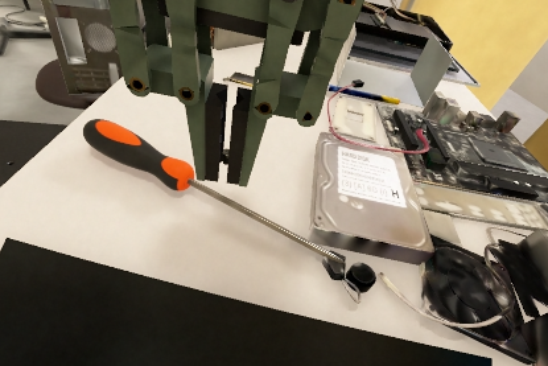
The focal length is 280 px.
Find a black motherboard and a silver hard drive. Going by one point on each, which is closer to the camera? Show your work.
Black motherboard: at (485, 163), depth ≈ 37.1 cm
Silver hard drive: at (386, 219), depth ≈ 24.3 cm
Comparison: 24.3 < 37.1
Closer to the camera: silver hard drive
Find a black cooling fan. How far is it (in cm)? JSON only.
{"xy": [482, 313], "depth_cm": 21.5}
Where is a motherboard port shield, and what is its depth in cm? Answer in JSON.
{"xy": [433, 201], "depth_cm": 30.1}
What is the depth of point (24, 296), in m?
0.161
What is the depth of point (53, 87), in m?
0.933
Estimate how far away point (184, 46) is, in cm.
10.4
